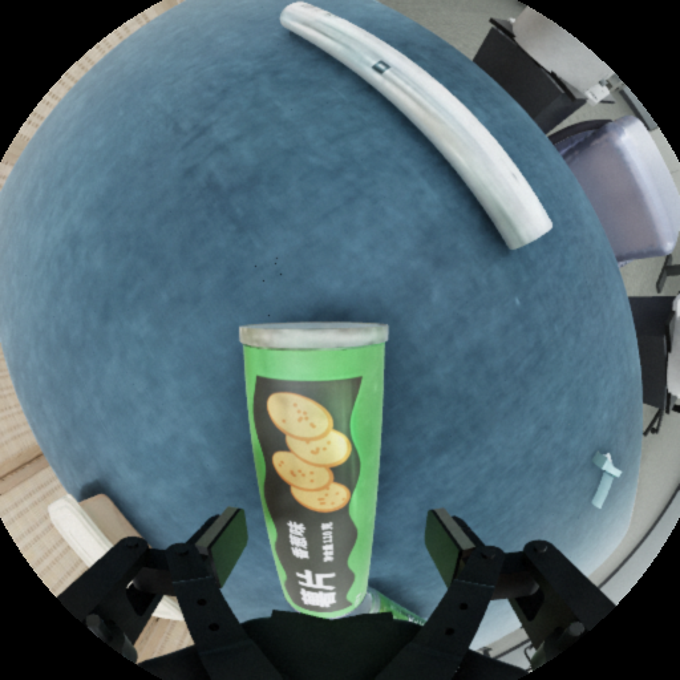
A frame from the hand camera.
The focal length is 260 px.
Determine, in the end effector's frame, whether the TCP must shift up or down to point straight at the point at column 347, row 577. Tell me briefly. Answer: Move down.
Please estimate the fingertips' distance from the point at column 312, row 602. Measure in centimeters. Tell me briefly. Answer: 8.1 centimetres in a straight line.
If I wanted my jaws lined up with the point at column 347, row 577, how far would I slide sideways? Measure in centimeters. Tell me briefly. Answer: 0.6 centimetres to the right.
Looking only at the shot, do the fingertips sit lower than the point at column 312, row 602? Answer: No.
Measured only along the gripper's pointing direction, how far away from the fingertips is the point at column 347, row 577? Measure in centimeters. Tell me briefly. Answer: Roughly 1.1 centimetres.
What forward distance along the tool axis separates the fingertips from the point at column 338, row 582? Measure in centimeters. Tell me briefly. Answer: Looks like 0.9 centimetres.
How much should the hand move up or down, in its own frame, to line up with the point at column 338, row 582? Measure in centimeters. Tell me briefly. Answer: You need 5.1 centimetres down.
